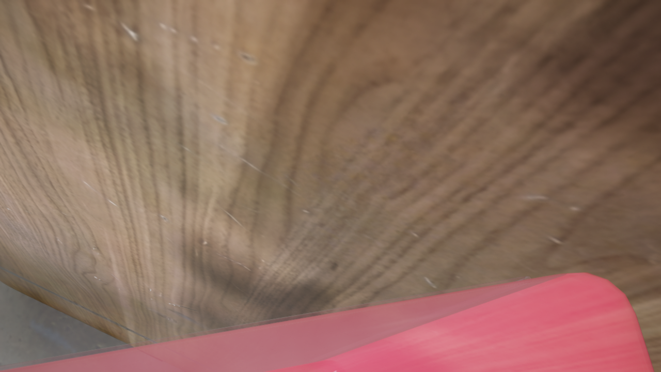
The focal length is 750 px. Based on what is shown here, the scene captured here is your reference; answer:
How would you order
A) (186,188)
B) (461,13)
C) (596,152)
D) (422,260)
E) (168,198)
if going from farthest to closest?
1. (168,198)
2. (186,188)
3. (422,260)
4. (596,152)
5. (461,13)

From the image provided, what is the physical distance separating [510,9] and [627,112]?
0.107ft

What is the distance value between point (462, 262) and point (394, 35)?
117mm

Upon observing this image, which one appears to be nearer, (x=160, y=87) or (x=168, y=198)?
(x=160, y=87)

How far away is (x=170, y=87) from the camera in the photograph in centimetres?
22.5

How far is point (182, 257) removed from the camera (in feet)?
1.405

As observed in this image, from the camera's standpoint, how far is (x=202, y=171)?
0.281 m

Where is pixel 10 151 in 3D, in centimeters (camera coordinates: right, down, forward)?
(-16.2, -1.8, 37.8)

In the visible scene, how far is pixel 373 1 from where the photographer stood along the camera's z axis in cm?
14.7

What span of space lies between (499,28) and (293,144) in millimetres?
97

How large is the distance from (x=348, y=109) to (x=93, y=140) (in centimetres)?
15.2

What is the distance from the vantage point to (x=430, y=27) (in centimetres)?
14.6

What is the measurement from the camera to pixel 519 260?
0.229m

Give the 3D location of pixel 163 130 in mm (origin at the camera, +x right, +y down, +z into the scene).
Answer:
(-58, -19, 259)

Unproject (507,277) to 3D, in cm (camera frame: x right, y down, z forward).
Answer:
(5.8, 3.0, 24.6)

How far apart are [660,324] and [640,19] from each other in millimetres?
135

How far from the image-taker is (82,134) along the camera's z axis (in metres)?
0.302

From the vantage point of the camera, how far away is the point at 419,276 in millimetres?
282

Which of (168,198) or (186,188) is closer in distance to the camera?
(186,188)

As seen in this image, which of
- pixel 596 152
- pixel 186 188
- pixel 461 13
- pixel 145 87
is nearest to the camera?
pixel 461 13

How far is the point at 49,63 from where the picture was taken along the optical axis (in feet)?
0.817

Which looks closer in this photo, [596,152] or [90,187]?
[596,152]

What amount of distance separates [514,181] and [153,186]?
0.187 metres
